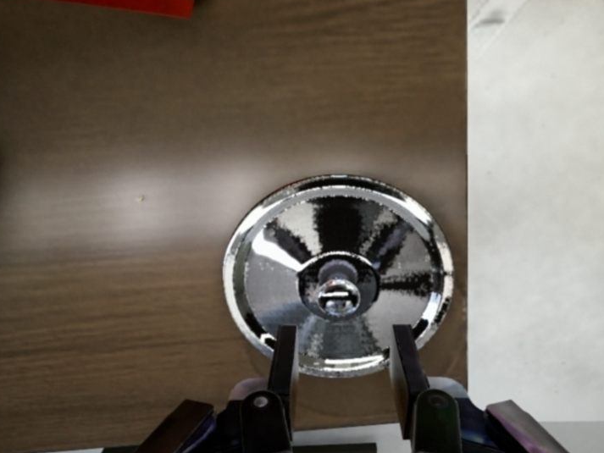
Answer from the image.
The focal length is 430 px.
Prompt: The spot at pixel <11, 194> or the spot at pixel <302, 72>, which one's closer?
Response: The spot at pixel <302, 72>.

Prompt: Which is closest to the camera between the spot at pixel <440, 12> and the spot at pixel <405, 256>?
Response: The spot at pixel <440, 12>.

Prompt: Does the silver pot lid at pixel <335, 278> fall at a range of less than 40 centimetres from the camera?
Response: Yep.

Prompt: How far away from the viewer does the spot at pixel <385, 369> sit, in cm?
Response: 20.1 centimetres.

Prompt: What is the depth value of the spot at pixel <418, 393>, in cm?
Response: 13.2 centimetres.

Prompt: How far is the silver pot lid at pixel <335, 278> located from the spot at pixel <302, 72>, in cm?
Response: 8.2 centimetres.

